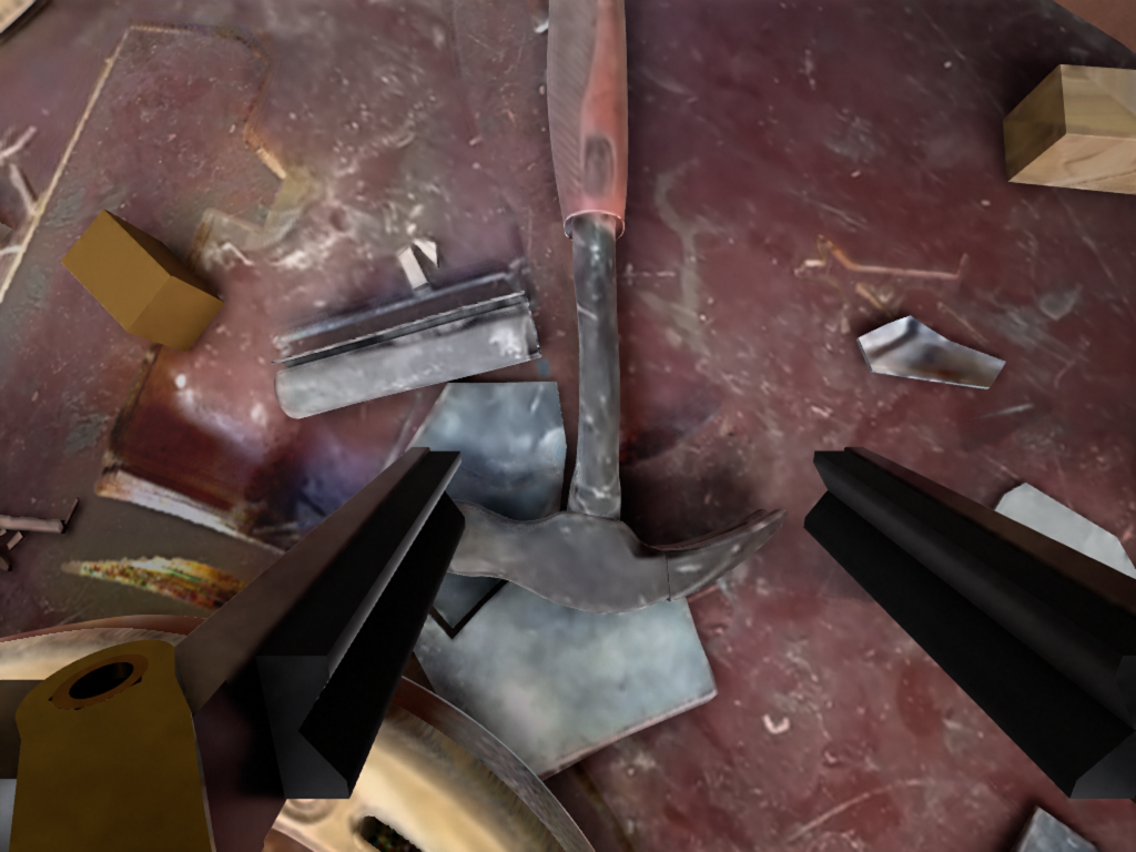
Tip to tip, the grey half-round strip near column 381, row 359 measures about 11 centimetres.
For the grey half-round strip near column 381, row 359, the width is 3 centimetres.
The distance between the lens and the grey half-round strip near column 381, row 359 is 20 centimetres.
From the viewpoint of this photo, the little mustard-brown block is 22 centimetres away.
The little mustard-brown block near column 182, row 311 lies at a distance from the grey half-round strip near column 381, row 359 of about 11 centimetres.
